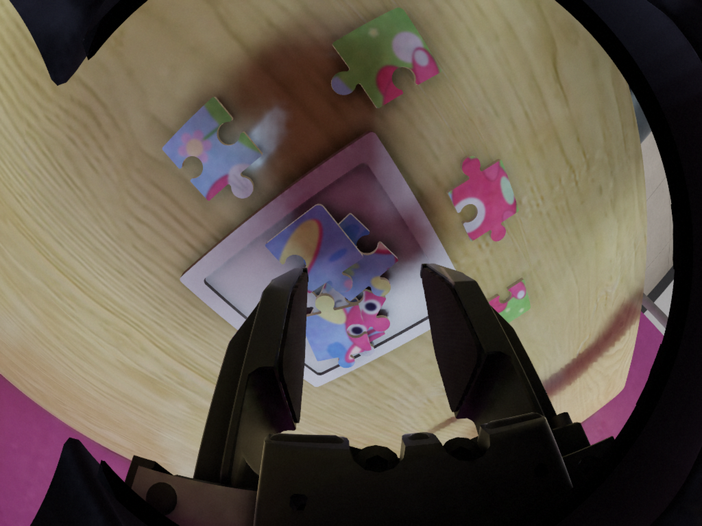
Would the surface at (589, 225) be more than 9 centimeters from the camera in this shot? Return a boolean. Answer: true
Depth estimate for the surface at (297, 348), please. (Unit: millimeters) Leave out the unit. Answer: 79
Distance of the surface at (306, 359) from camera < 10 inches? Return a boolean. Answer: true
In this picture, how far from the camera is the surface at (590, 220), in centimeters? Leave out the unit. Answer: 14.6
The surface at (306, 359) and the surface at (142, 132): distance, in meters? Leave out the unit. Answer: 0.145
